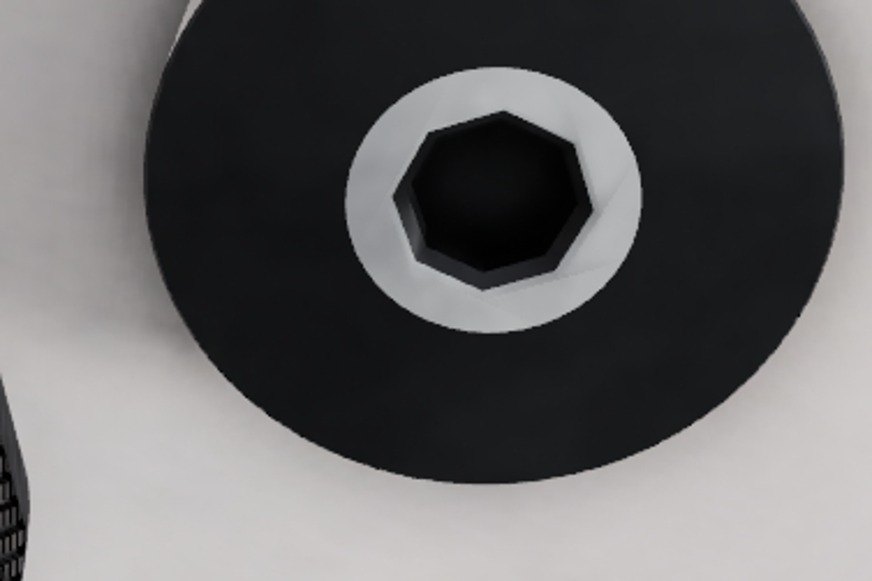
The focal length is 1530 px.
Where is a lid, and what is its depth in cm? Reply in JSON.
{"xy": [486, 89], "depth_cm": 11.0}
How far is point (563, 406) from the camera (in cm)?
12.3
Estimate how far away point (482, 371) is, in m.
0.12
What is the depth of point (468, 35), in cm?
10.8
